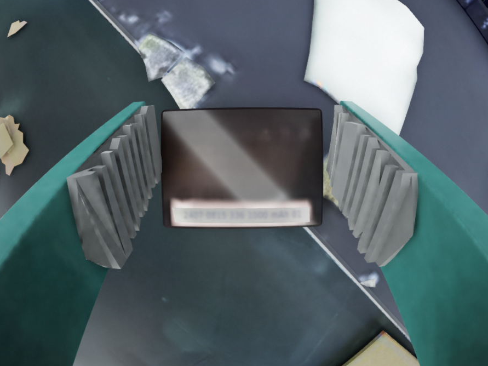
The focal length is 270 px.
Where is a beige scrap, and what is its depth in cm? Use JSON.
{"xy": [1, 143], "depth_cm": 13.4}
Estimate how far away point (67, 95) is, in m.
0.142
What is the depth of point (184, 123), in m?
0.086
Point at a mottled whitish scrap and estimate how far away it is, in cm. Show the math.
Location: (182, 82)
Opposite edges: (173, 98), (203, 67)
Apparent size = sqrt((203 - 173)^2 + (98 - 67)^2) = 43 px
True size ≈ 2.0 cm
Distance from the camera = focal length * true size / apparent size = 270 * 2.0 / 43 = 12.6 cm
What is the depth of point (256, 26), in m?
0.123
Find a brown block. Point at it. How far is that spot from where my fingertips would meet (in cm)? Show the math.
Where the fingertips would meet: at (243, 136), depth ≈ 8.3 cm
Brown block: at (200, 166), depth ≈ 8.6 cm
Ahead = object depth - fingertip depth = 8.6 - 8.3 = 0.3 cm
Right of the fingertips ≈ -1.4 cm
Down from the fingertips ≈ 0.9 cm
Distance = sqrt(ahead^2 + right^2 + down^2) = sqrt(0.3^2 + (-1.4)^2 + 0.9^2) = 1.7 cm
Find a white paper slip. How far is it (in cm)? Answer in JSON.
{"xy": [353, 54], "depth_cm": 12.4}
